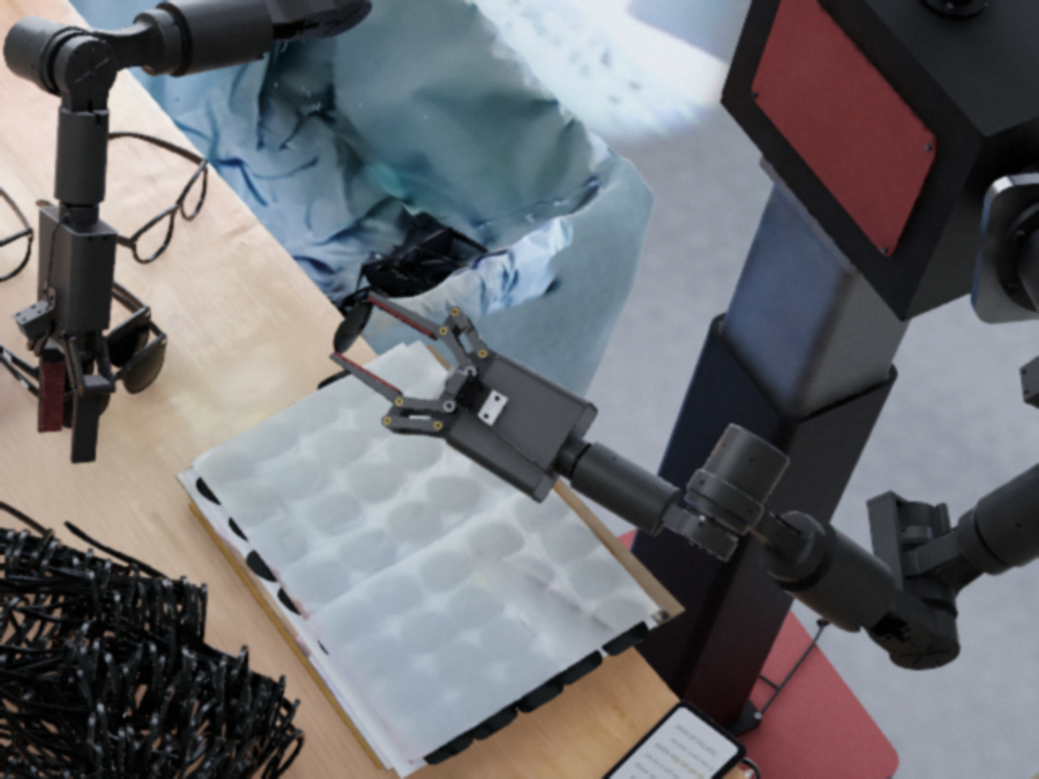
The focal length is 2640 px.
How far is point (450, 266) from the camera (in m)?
3.228
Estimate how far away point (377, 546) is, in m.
2.559
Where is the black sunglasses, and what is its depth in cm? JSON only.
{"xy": [137, 380], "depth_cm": 267.4}
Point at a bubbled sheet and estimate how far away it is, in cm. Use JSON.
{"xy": [474, 567], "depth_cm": 256.3}
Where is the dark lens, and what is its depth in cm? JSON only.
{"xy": [344, 331], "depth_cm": 231.9}
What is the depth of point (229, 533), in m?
2.549
